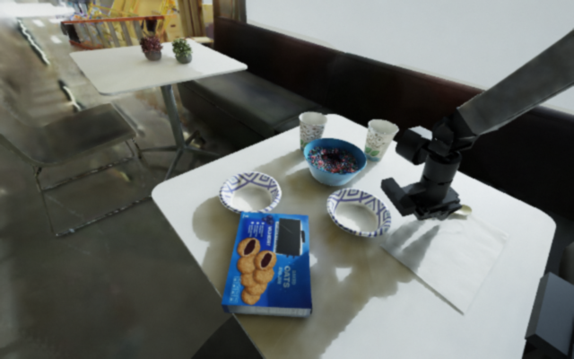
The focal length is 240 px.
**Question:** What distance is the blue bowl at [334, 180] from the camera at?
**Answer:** 65.2 centimetres

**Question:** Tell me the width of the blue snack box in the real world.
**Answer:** 14.4 centimetres

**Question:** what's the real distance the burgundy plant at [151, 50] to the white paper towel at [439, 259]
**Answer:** 164.6 centimetres

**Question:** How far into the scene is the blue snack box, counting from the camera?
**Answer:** 45.4 centimetres

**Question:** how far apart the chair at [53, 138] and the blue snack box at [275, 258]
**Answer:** 161.5 centimetres

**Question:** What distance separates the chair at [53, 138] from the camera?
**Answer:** 136.2 centimetres

